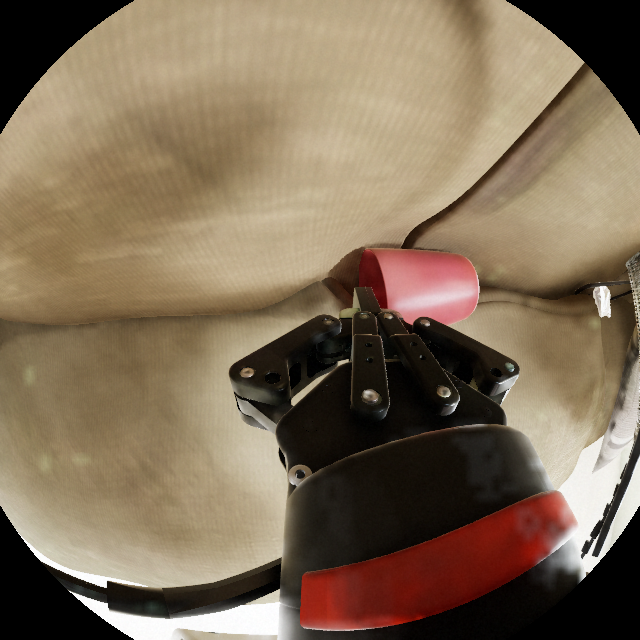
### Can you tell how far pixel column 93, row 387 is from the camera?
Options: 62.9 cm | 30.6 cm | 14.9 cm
14.9 cm

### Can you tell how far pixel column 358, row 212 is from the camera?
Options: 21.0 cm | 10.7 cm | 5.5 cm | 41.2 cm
10.7 cm

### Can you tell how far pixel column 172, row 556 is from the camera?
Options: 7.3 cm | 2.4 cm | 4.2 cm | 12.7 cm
12.7 cm

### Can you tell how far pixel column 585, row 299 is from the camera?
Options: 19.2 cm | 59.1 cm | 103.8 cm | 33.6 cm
19.2 cm

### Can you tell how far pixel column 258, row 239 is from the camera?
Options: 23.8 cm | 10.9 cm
10.9 cm

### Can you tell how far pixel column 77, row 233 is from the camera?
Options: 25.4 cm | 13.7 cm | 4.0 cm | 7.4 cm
7.4 cm

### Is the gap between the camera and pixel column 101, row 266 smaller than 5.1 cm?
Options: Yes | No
No

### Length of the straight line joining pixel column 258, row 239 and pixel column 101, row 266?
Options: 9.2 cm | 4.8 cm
9.2 cm

